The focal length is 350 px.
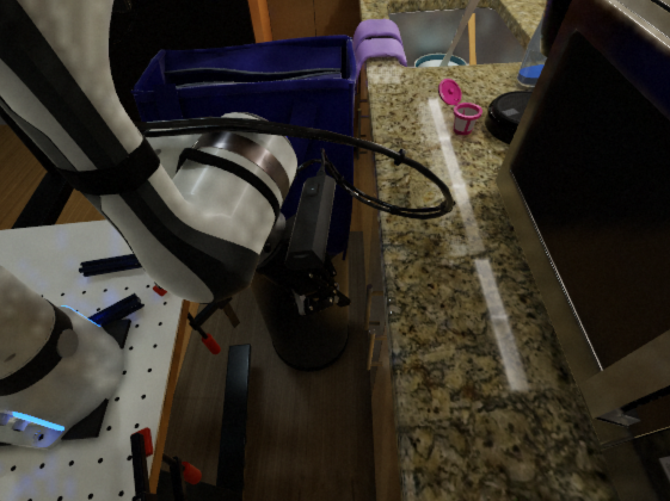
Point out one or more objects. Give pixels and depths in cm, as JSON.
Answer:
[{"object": "pink reusable coffee pod", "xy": [447, 88], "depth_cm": 67.5}]

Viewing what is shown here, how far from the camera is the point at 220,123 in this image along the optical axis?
28.7 centimetres

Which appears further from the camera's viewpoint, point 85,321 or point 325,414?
point 325,414

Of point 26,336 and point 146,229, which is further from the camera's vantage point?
point 26,336

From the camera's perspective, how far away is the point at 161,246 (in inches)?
9.40

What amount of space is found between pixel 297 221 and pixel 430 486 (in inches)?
11.92

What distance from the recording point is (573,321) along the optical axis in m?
0.39

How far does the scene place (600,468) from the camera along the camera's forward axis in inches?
14.03

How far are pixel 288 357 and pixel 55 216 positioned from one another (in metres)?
0.83

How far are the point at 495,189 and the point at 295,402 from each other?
101.9cm

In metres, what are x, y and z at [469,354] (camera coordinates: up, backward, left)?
(-0.124, -0.428, -0.160)

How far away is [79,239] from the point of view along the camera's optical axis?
66.8 centimetres

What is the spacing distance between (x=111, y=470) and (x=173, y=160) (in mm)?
397

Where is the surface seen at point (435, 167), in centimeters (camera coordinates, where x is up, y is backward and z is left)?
(14.9, -63.9, -17.9)

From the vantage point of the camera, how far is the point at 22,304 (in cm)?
35.7

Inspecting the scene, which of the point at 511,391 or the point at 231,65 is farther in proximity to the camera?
the point at 231,65

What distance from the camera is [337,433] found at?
1.20 m

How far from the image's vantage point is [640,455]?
1.005 ft
